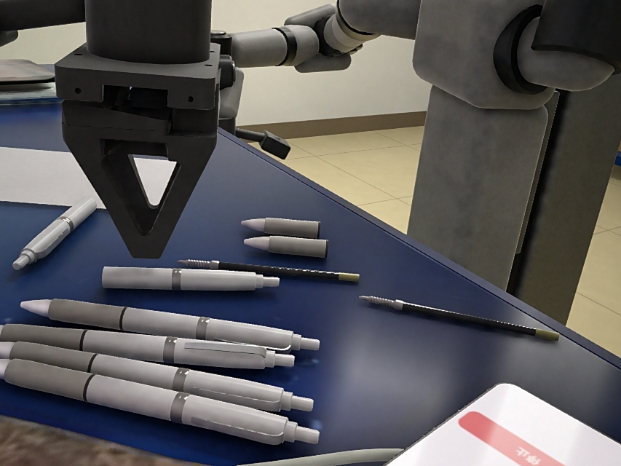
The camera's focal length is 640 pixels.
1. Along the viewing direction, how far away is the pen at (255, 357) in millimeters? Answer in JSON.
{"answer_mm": 290}
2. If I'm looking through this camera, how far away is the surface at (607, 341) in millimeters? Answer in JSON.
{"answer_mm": 1774}
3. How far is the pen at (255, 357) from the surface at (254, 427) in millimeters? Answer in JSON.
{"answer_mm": 46}
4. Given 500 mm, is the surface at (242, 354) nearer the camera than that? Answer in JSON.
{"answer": true}
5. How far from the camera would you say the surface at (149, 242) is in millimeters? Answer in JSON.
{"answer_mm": 324}
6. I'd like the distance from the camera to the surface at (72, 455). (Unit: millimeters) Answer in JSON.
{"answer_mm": 233}
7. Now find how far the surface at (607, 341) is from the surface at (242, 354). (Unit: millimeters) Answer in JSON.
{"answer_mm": 1732}
